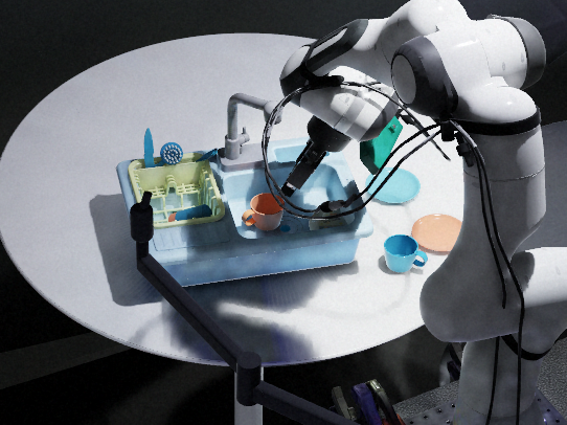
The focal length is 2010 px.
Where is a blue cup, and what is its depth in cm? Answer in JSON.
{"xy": [394, 252], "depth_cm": 342.9}
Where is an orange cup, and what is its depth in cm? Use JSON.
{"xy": [271, 214], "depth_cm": 339.3}
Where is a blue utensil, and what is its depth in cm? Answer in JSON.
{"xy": [169, 150], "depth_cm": 344.0}
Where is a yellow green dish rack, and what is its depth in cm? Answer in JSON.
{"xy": [184, 170], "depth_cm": 346.4}
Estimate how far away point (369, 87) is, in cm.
307.3
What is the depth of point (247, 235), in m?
3.414
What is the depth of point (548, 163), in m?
4.084
